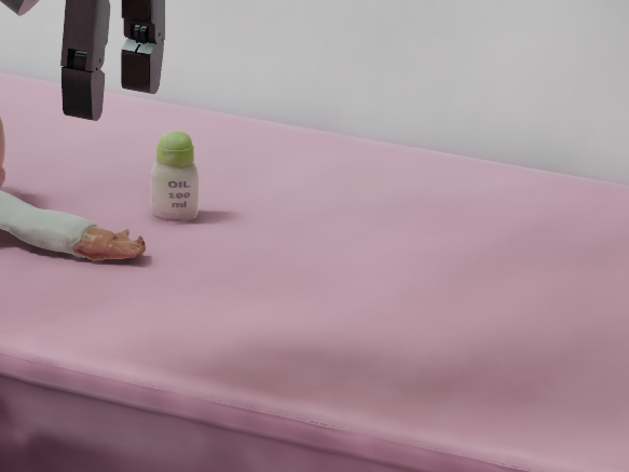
The camera sees the white bottle near (175, 201) at a depth of 401 cm.
The straight-line distance between the white bottle near (175, 201) and point (414, 341) is 44 cm.
The distance from the camera to point (503, 36) is 423 cm.
